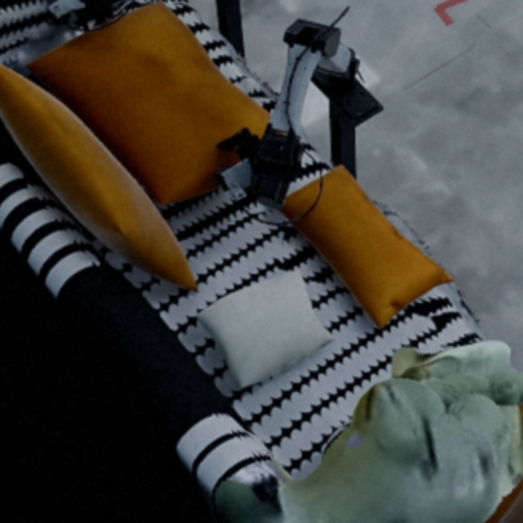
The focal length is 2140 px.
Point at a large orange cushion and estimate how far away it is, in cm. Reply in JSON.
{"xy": [108, 200], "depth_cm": 426.5}
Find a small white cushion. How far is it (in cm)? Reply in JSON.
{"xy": [273, 319], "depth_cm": 441.7}
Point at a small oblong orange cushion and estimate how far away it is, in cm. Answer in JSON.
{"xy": [351, 219], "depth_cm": 452.2}
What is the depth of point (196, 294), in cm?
456.7
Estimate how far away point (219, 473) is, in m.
4.024
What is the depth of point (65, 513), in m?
4.737
